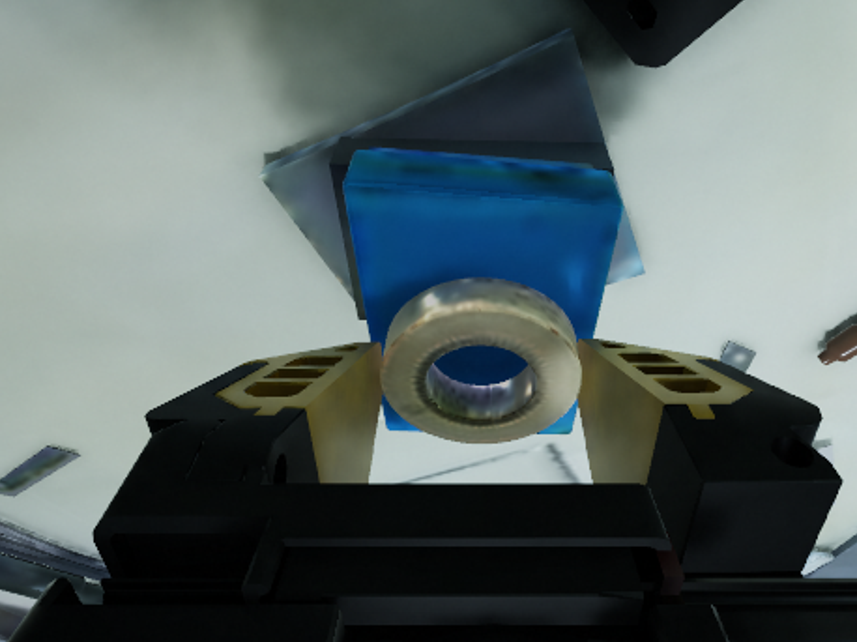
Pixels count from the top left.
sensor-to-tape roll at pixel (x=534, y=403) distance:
15 cm
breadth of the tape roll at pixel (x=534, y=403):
5 cm
